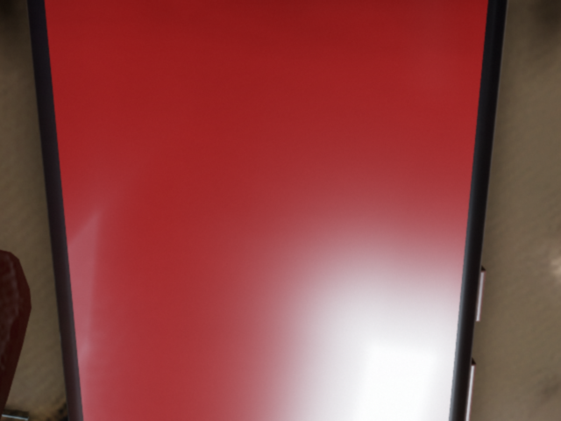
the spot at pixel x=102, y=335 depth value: 12.8 cm
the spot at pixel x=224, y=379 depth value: 13.0 cm
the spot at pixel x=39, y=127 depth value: 11.8 cm
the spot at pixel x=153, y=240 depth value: 12.2 cm
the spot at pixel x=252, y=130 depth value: 11.6 cm
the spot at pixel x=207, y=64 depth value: 11.3 cm
